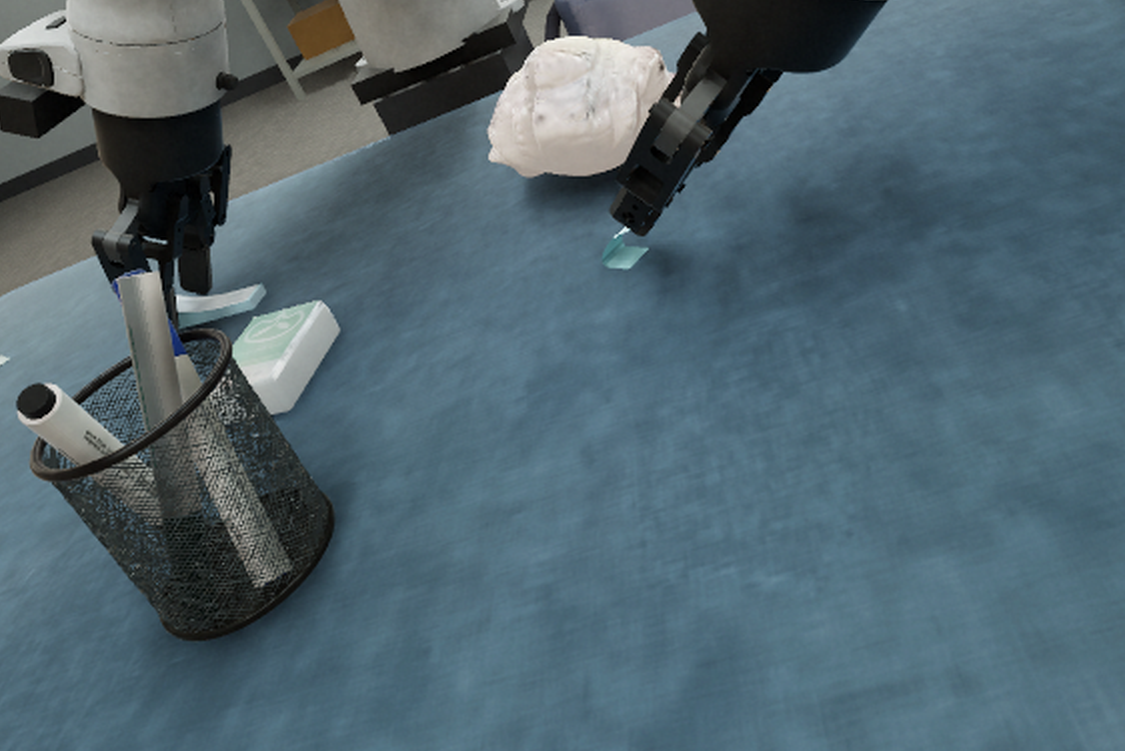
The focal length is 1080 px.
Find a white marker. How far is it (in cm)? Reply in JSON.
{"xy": [89, 437], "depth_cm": 39.9}
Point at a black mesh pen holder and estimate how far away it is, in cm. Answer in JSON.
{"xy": [237, 603], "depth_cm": 45.0}
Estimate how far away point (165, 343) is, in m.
0.44
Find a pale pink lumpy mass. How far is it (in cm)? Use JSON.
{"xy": [571, 125], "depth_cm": 61.5}
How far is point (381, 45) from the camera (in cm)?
105.4
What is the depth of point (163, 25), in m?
0.60
